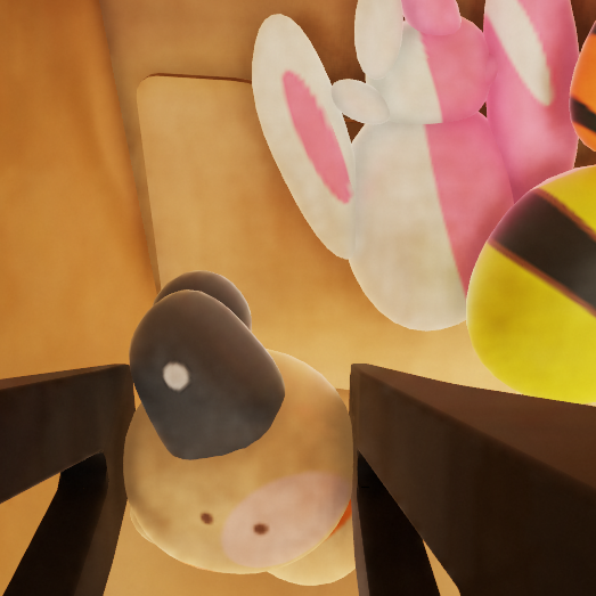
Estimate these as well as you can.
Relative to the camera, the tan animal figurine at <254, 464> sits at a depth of 7.8 cm.
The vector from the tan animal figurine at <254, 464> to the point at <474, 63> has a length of 7.1 cm.
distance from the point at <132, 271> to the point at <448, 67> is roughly 9.1 cm
